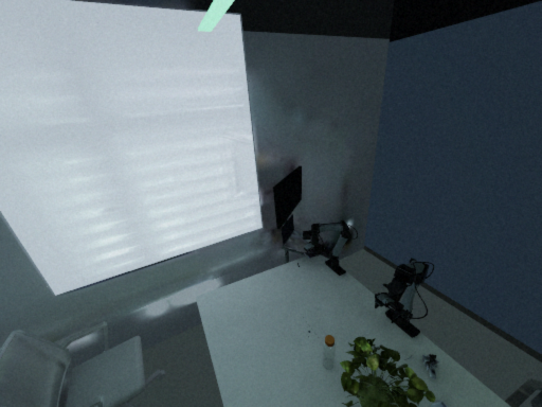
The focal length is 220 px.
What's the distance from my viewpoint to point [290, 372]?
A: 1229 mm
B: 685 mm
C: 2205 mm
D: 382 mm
A
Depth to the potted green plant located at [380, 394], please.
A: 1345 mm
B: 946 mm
B
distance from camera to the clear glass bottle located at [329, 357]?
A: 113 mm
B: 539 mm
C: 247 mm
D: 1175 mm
D
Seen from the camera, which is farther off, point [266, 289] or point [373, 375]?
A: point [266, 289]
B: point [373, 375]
A
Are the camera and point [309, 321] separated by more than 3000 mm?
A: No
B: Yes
A
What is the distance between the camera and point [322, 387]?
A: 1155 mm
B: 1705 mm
A
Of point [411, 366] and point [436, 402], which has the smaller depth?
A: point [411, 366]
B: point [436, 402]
B
